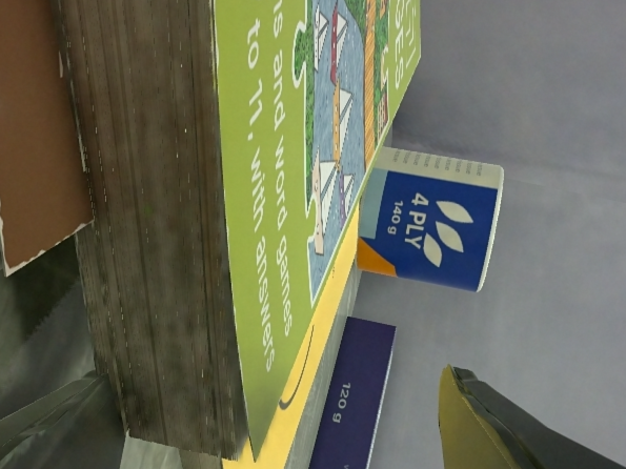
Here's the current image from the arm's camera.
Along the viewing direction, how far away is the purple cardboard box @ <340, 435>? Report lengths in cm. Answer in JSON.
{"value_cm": 56.9}
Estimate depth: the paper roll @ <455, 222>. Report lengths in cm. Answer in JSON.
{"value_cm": 55.3}
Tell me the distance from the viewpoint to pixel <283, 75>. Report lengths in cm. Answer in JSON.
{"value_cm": 12.0}
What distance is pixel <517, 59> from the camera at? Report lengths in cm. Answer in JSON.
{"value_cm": 56.3}
